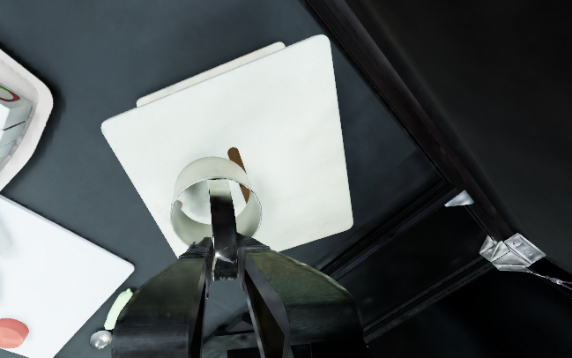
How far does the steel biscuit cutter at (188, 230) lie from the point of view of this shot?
166 mm
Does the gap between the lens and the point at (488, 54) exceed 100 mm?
Yes
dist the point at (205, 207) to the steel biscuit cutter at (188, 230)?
30 mm
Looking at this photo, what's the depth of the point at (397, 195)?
390 mm
